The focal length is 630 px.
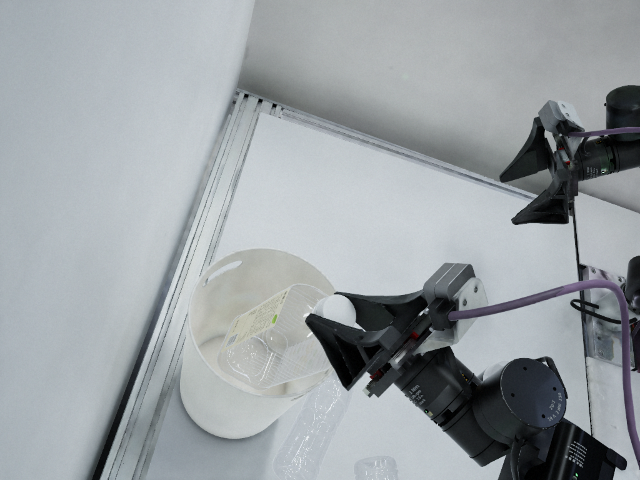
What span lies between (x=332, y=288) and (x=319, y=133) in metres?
0.541

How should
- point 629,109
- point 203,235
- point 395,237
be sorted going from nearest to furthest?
point 629,109
point 203,235
point 395,237

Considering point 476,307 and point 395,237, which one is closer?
point 476,307

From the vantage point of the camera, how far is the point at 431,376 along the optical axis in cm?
54.4

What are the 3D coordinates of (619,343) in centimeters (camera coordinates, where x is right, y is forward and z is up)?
(56.4, 117.7, -19.5)

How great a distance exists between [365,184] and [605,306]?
50.6 cm

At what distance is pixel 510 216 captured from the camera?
4.218 ft

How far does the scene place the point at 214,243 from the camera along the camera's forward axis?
1078 millimetres

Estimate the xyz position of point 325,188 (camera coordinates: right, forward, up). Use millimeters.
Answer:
(10, 1181, 97)

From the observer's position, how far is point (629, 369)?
0.560 m

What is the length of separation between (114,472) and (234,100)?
2.503 ft

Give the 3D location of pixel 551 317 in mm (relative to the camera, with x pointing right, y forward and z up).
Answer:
(437, 1179, -147)

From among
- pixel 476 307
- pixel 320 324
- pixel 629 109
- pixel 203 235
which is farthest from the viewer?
pixel 203 235

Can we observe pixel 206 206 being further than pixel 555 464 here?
Yes

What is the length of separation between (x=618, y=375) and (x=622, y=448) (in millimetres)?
137

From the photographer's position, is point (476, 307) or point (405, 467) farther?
point (405, 467)

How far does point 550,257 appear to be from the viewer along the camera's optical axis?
4.128ft

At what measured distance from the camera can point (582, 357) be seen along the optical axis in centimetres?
115.2

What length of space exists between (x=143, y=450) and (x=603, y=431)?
0.763m

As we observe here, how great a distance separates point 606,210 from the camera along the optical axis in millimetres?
1374

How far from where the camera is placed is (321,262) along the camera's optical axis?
3.587 ft

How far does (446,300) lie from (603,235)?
3.202 feet

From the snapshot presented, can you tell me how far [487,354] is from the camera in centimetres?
109.4
